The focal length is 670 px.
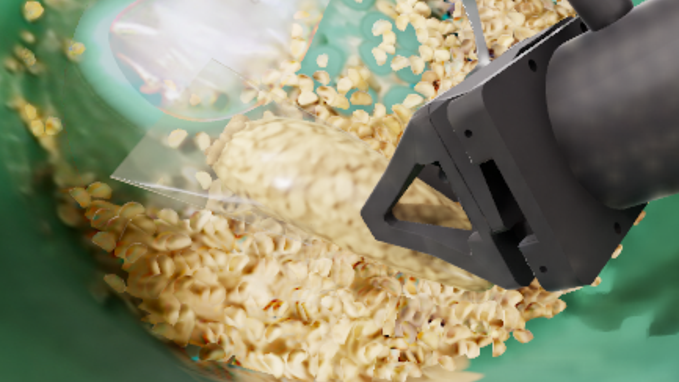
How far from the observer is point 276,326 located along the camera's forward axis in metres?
0.286

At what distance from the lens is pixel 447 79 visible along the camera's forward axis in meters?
0.359

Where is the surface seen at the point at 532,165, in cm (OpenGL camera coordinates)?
(5.4, 0.7, -18.1)

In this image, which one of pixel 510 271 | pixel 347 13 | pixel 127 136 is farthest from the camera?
pixel 347 13

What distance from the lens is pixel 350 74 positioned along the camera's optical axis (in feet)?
1.159

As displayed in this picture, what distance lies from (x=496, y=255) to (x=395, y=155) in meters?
0.049

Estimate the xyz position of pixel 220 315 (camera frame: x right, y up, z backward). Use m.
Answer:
(-0.051, -0.055, -0.293)

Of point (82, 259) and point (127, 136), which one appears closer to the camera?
point (82, 259)

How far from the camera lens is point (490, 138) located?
17.9cm

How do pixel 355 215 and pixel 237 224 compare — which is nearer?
pixel 355 215

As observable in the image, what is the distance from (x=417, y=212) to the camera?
27.5 centimetres

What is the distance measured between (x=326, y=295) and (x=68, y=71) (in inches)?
7.00

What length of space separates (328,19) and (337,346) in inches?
7.33

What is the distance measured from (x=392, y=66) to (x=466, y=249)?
159mm

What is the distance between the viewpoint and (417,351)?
0.285 metres

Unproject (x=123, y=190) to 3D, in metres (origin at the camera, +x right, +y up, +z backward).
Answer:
(-0.101, 0.000, -0.324)

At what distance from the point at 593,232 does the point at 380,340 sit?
0.420ft

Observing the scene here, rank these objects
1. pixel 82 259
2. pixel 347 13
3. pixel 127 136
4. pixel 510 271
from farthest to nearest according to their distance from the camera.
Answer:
1. pixel 347 13
2. pixel 127 136
3. pixel 82 259
4. pixel 510 271

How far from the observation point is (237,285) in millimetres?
300

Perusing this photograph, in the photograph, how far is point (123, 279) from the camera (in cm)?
30.1

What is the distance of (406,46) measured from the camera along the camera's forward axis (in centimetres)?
37.3

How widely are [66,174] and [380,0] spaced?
7.59 inches
